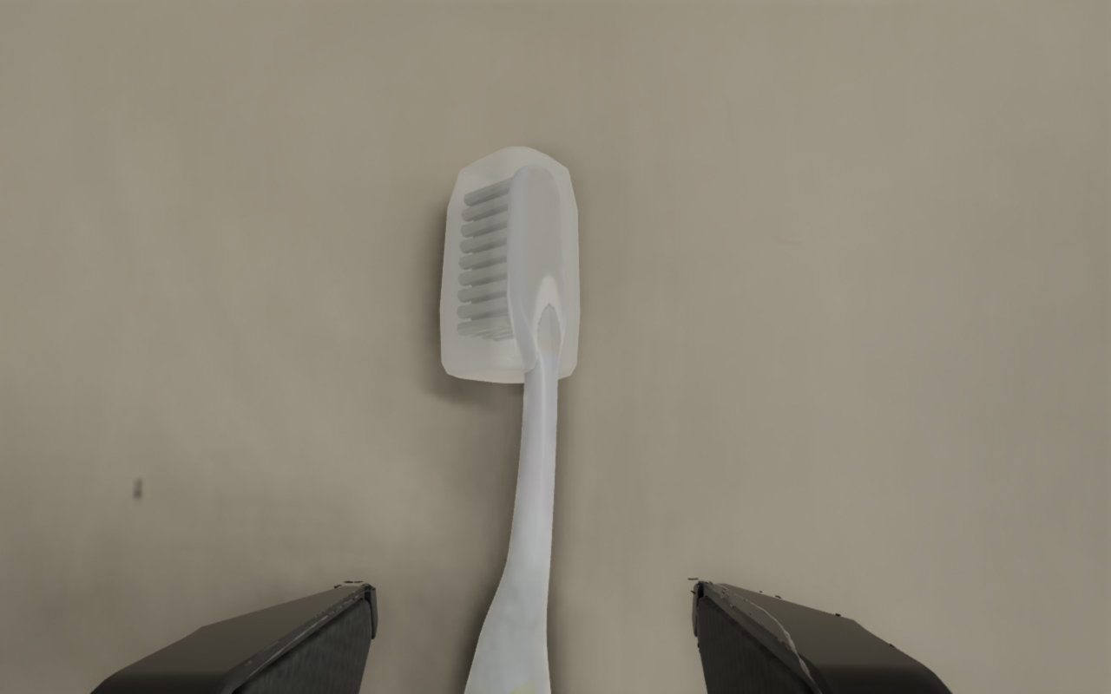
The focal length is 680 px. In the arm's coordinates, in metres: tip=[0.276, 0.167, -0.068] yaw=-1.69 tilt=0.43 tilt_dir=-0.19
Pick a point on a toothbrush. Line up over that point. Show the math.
Toothbrush: at (511, 666)
Where the gripper would land: (545, 542)
Offset right in the picture: about -0.004 m
Offset up in the picture: about -0.016 m
Picture right, in the arm's axes = (cos(yaw), sin(yaw)) = (cos(-1.69), sin(-1.69)) = (-0.119, -0.993)
Picture up, in the arm's axes = (-sin(yaw), cos(yaw)) = (0.993, -0.119)
Move = offset right * picture right + offset up * picture up = -0.004 * (-0.119, -0.993) + (-0.016) * (0.993, -0.119) = (-0.015, 0.006) m
Target = tip + move = (0.276, 0.167) + (-0.015, 0.006) = (0.261, 0.173) m
Length of the move = sqrt((-0.015)^2 + 0.006^2) = 0.016 m
Lined up already (within 0.02 m)? 0.016 < 0.02, so yes
